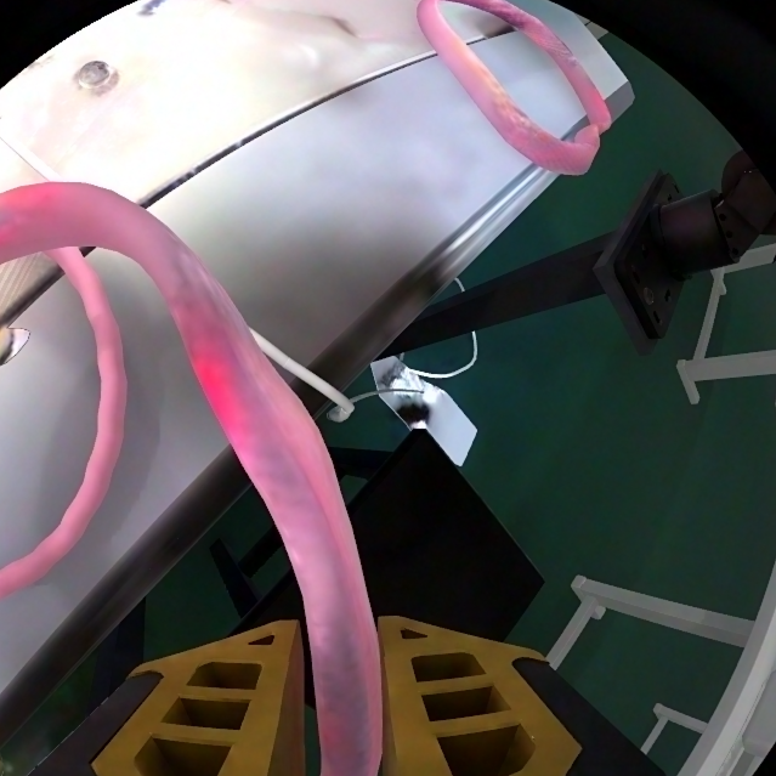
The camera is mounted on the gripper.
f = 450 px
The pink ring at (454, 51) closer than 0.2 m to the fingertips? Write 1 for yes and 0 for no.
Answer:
0
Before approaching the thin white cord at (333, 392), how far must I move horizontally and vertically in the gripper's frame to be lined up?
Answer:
left by 0.002 m, up by 0.023 m
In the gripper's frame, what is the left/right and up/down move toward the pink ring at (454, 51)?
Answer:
right by 0.077 m, up by 0.228 m
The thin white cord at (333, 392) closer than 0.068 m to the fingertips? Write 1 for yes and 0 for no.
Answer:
0
